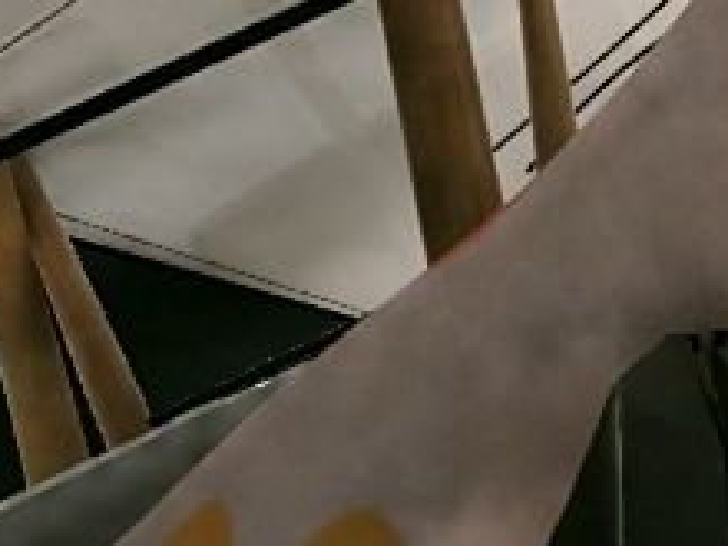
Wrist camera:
Prompt: How far away does the surface at (723, 196) sit from the point where this was shot?
Response: 11.4cm

Prompt: At what distance from the camera does the surface at (57, 173) appear?
Response: 90.4cm

Prompt: How far off is the surface at (282, 114) from whoever took this picture?
Response: 92.4cm

